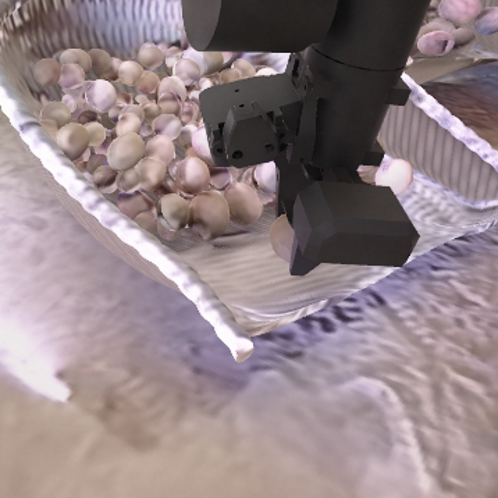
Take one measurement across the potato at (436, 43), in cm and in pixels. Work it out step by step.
Physical size ≈ 5.5 cm
Opposite edges: (417, 43), (454, 43)
Apparent size = 454 − 417 = 37 px
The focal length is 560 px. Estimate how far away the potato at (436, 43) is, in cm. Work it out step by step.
Distance from the camera = focal length × physical size / apparent size = 560 × 5.5 / 37 = 83.2 cm
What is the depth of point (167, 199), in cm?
49.5
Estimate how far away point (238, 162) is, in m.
0.314
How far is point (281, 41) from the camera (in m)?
0.274
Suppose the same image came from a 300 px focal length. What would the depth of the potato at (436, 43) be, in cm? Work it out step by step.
Distance from the camera = focal length × physical size / apparent size = 300 × 5.5 / 37 = 44.6 cm
